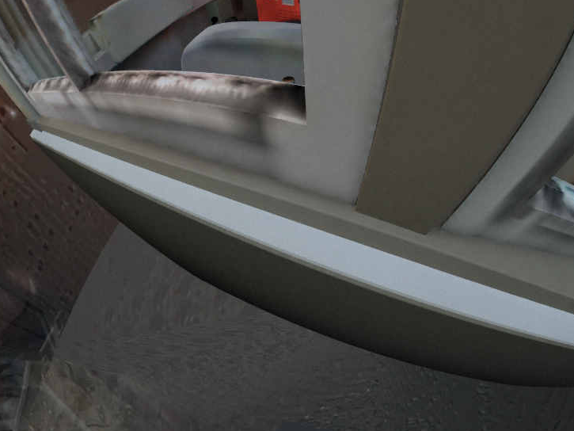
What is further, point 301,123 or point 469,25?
point 301,123

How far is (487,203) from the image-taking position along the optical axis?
122 mm

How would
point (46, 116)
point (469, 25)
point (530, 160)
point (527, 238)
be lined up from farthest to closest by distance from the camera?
point (46, 116)
point (527, 238)
point (530, 160)
point (469, 25)

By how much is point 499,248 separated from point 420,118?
135 millimetres

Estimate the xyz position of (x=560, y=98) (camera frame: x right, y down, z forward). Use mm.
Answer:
(106, -45, 53)

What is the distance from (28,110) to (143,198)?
1.260 feet

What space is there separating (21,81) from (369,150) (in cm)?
54.2

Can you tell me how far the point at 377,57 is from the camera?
3.18 inches

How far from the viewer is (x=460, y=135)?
87 millimetres

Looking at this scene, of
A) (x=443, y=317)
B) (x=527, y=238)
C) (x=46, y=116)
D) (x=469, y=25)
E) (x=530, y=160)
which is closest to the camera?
(x=469, y=25)

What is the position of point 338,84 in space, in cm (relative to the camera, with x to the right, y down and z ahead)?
(2.2, -5.5, 10.0)

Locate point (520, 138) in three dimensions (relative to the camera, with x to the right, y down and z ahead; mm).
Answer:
(102, -33, 78)

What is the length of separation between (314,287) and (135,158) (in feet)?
0.75

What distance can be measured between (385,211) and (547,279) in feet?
0.52

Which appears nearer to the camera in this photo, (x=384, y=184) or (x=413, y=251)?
(x=384, y=184)

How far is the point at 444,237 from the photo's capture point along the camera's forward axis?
0.16 meters

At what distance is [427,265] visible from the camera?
180 millimetres

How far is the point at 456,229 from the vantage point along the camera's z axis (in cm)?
15.5

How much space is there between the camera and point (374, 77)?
0.09 metres

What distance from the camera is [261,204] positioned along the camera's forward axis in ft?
0.67

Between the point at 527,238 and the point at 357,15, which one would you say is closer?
the point at 357,15

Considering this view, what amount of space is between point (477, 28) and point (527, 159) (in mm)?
74

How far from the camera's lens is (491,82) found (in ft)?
0.20
